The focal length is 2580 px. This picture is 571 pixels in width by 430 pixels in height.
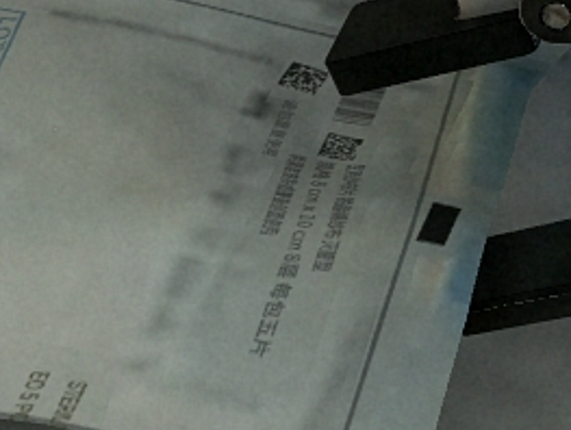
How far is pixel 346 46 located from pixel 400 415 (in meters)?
0.06

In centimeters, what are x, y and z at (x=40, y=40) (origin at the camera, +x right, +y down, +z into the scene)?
(-4.7, -3.4, 49.7)

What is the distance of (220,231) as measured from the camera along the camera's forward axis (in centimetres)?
45.8

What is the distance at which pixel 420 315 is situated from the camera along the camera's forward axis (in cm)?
44.4

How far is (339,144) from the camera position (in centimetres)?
47.9

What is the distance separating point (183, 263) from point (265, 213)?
0.060 feet

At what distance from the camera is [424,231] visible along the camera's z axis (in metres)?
0.45

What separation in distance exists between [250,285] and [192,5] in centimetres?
7.9

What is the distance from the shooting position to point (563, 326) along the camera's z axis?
1.652 ft

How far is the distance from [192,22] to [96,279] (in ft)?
0.23

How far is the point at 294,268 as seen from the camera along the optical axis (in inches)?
17.78

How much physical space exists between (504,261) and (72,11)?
3.97 inches

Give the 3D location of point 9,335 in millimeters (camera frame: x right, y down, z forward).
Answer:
(-48, 21, 451)

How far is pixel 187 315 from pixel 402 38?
0.06 m

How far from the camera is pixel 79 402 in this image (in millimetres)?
442

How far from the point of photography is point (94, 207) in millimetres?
464

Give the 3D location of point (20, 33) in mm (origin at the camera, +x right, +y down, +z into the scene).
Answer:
(-51, -35, 499)

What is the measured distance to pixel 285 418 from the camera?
17.21 inches
